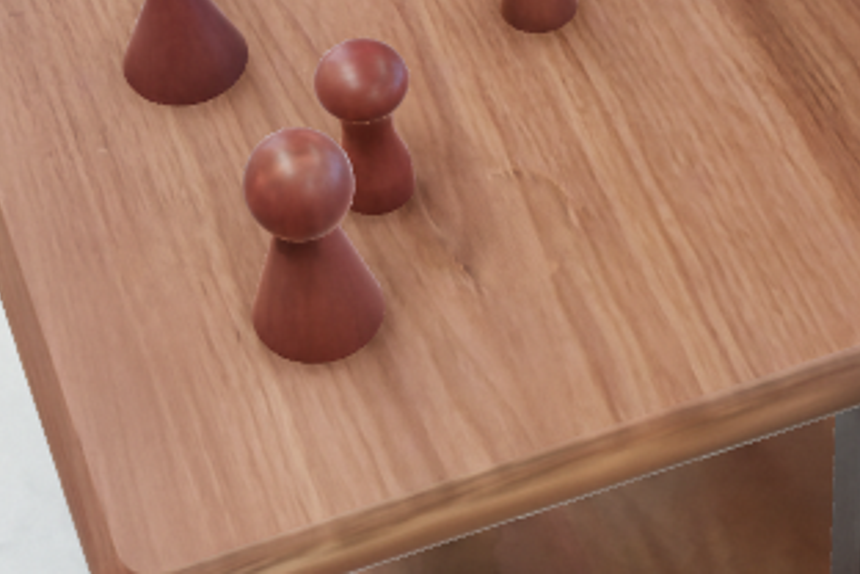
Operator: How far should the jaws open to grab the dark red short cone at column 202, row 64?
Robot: Best guess: 3.8cm.
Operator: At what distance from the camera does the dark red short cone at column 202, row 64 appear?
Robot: It's about 97.5cm away.
